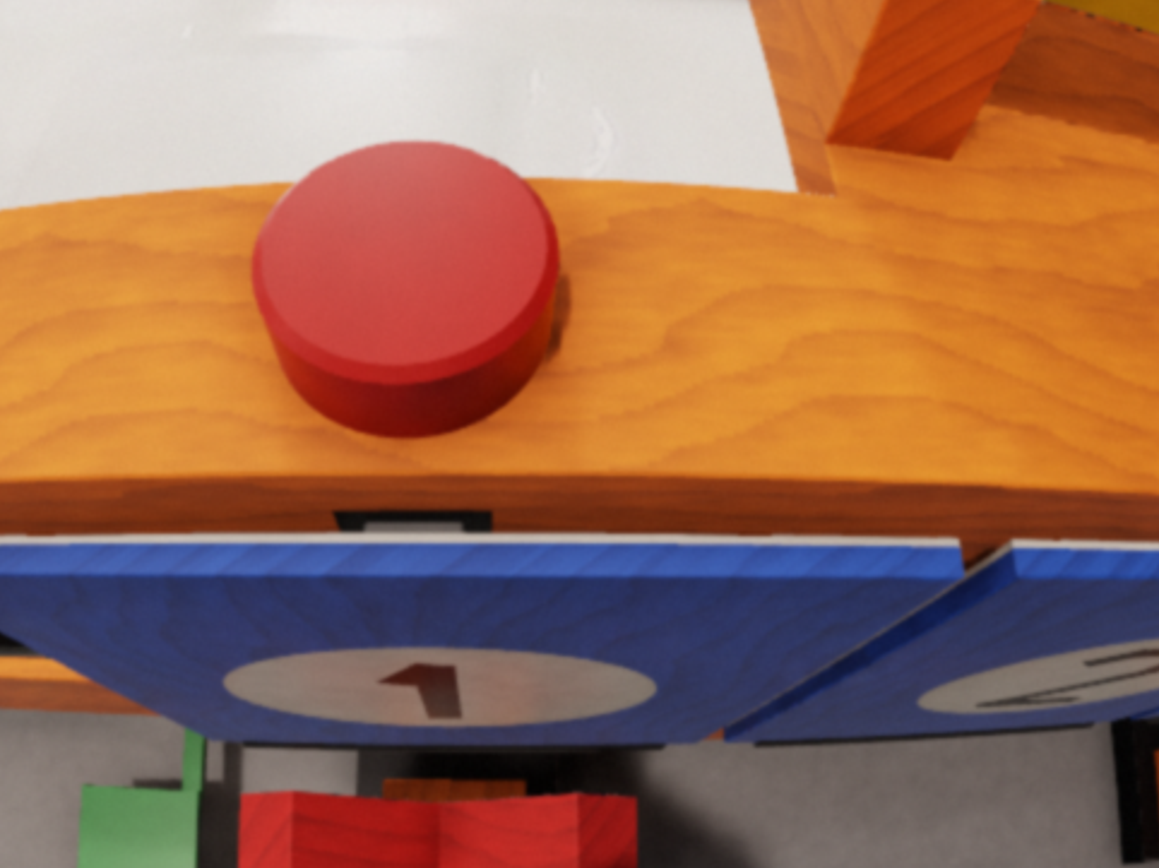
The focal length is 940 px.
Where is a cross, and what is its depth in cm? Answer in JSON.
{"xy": [506, 840], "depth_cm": 12.2}
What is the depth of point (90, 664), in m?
0.117
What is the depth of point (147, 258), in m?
0.080
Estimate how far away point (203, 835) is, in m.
0.228
